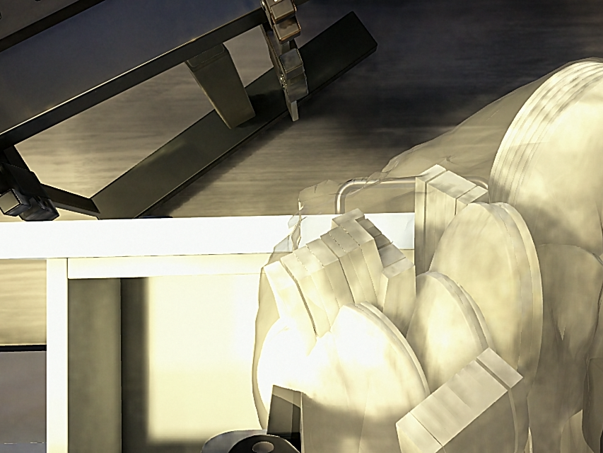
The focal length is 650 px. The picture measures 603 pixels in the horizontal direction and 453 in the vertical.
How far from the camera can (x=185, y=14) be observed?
371 millimetres

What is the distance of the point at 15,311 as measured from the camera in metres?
1.165

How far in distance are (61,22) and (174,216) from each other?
2.644ft

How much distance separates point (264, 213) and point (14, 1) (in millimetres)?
813

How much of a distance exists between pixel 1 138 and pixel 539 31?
104.6cm

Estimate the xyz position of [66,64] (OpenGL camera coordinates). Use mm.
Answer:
(-132, 91, -371)

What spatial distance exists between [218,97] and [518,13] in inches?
24.04

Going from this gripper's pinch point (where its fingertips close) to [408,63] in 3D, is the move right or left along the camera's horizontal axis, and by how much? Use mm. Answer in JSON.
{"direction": "right", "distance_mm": 159}

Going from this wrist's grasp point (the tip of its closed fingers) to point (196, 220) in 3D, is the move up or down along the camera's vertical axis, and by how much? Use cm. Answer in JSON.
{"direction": "up", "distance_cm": 4.4}

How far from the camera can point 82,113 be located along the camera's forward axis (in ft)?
3.886

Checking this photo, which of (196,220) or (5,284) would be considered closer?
(196,220)

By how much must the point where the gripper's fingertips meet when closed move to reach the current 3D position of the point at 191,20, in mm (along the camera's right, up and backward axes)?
(-97, 157, -205)

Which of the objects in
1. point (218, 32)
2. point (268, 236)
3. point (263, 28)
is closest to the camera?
point (268, 236)

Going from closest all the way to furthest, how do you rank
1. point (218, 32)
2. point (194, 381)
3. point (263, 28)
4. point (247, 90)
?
point (218, 32), point (263, 28), point (194, 381), point (247, 90)

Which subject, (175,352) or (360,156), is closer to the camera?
(175,352)

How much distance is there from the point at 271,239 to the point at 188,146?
80.1 cm

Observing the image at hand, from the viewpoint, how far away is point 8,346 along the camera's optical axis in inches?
45.07

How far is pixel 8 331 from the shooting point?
1.163 metres

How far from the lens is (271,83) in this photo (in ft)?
3.667

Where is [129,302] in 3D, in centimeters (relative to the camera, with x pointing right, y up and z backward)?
(-12.4, -5.5, -47.2)

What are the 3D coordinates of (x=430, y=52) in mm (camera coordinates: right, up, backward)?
(235, 316, -1174)

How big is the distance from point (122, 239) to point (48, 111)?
88 mm

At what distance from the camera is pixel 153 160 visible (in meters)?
1.115

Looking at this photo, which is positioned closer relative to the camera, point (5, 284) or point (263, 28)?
point (263, 28)

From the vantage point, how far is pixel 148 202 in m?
1.111

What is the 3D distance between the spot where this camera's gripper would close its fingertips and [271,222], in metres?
0.192

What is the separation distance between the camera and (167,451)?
465mm
